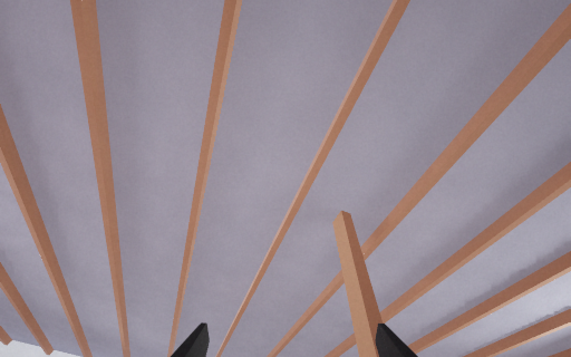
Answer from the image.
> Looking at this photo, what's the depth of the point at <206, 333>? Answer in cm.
9.9 cm
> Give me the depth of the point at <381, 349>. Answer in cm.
9.5 cm
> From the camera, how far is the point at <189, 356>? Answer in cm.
8.1 cm
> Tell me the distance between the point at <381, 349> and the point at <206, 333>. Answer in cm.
8.9 cm
